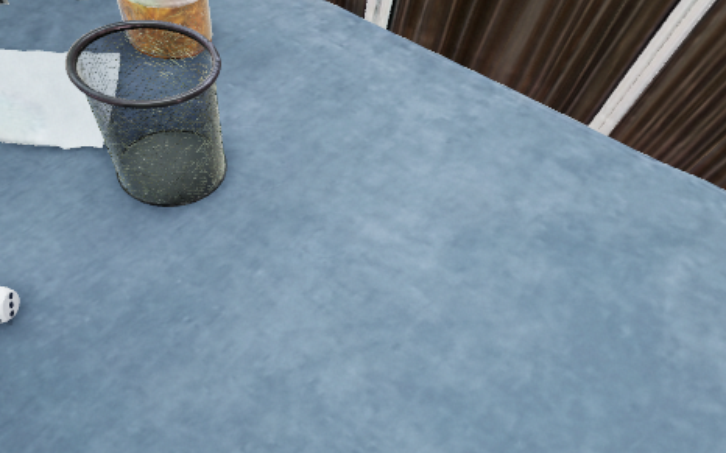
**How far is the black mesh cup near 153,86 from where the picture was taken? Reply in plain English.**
About 33 cm from the camera.

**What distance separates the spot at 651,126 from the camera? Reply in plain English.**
Depth: 78 cm.

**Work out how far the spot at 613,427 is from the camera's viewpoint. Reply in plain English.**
That's 28 cm.

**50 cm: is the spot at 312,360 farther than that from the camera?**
no

